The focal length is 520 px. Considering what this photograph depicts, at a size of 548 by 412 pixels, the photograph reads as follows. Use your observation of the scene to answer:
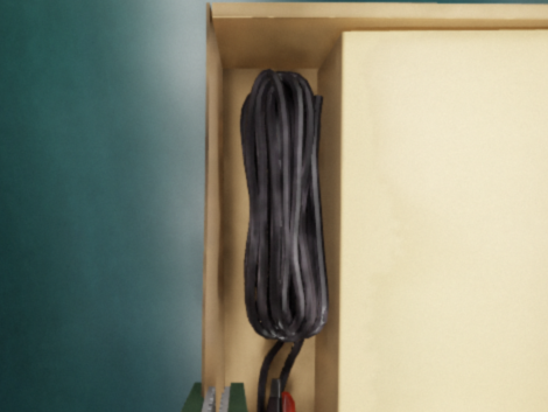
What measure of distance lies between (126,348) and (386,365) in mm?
125

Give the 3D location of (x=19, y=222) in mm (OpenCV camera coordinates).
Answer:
(-119, 8, 238)

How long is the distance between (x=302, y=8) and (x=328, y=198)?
0.070 meters

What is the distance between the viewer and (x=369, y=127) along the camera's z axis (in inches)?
6.98

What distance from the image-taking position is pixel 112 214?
239mm

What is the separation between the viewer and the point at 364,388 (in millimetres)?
179

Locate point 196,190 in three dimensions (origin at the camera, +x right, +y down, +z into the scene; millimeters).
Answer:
(-36, -7, 240)

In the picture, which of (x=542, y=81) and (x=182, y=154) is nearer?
(x=542, y=81)

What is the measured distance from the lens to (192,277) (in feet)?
0.790

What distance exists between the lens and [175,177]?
23.9cm

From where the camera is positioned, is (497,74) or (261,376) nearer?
(497,74)

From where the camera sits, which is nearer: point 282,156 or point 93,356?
point 282,156

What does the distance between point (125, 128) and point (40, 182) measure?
4.7 centimetres

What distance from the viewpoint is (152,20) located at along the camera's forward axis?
237mm

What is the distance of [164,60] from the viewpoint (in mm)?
238

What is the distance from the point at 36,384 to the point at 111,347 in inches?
1.59

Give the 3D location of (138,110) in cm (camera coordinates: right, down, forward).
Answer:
(-6.2, -4.4, 23.8)

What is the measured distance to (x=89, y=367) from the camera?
0.241m

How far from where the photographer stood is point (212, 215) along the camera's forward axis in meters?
0.185

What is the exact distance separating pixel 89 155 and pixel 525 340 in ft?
0.635

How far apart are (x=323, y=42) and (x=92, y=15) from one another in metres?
0.111
